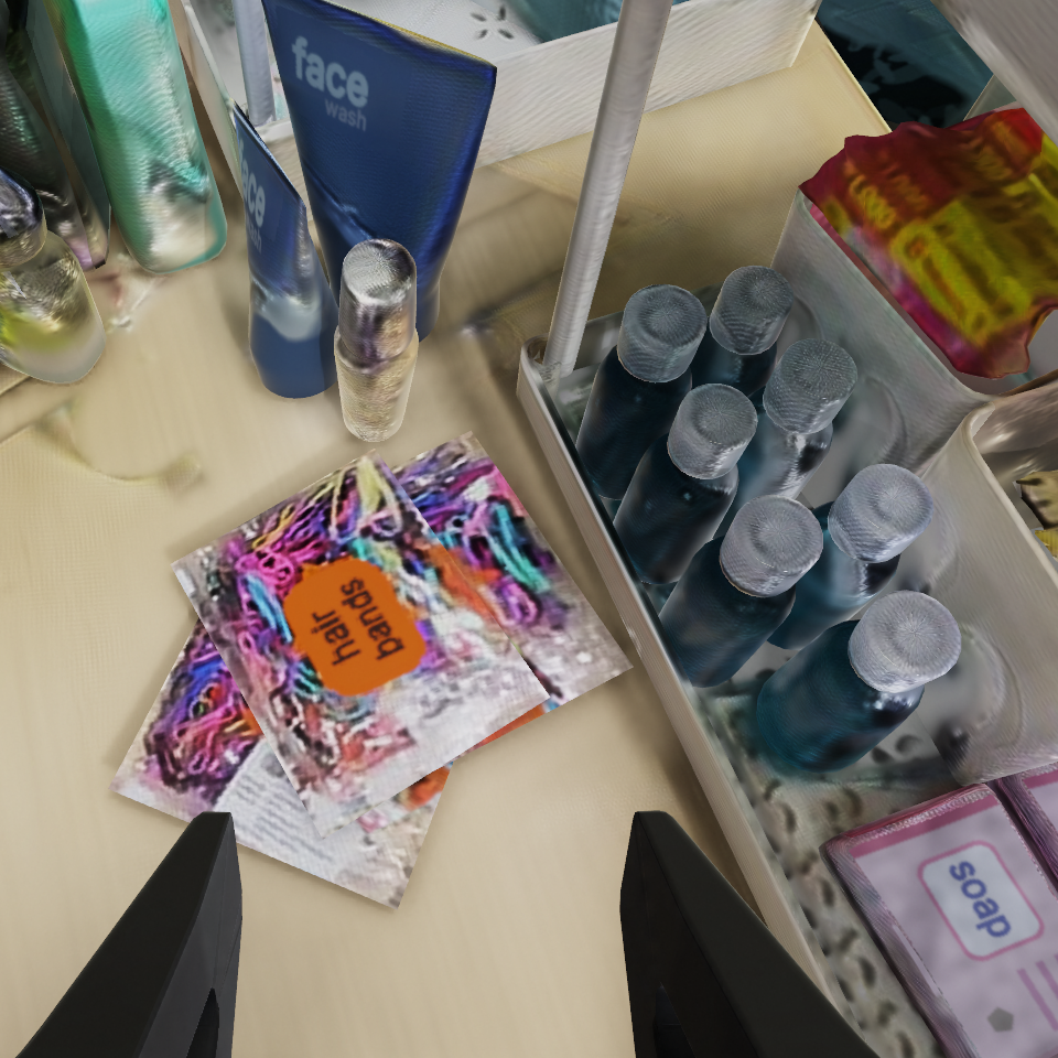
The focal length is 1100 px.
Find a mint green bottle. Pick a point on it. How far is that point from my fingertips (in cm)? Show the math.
Where the fingertips would meet: pixel (432, 852), depth: about 10.6 cm
Mint green bottle: pixel (142, 123), depth: about 38.5 cm
Forward = object depth - fingertip depth = 38.5 - 10.6 = 27.9 cm
Right of the fingertips: about -9.4 cm
Down from the fingertips: about -17.3 cm
Total distance = sqrt(forward^2 + right^2 + down^2) = sqrt(27.9^2 + (-9.4)^2 + (-17.3)^2) = 34.1 cm
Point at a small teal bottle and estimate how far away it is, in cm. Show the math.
Position in the image: (837, 679)
Opposite edges: (821, 633), (898, 726)
Apparent size = sqrt((898 - 821)^2 + (726 - 633)^2) = 121 px
Physical size: about 3.3 cm
Distance = focal length * physical size / apparent size = 1100 * 3.3 / 121 = 30.0 cm
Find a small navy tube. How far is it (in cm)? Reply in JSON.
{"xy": [309, 314], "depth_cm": 37.9}
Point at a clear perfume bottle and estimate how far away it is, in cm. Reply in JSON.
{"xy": [51, 316], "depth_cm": 39.2}
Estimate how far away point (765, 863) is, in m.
0.328
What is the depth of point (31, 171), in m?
0.398
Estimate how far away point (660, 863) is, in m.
0.092
